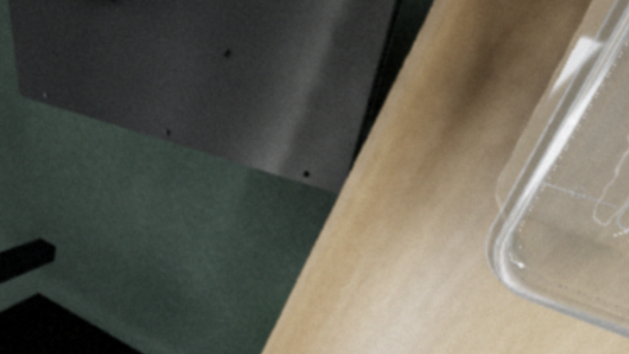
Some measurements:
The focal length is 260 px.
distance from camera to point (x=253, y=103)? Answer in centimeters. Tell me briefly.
Around 39.1 cm.
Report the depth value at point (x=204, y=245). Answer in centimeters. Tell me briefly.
Maybe 100.0 cm.
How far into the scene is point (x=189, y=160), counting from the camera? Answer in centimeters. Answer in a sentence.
It's roughly 93.5 cm from the lens.
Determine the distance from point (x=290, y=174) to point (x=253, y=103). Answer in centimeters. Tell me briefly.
Roughly 11.5 cm.
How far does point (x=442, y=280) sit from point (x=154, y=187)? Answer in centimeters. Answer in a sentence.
That's roughly 107.5 cm.
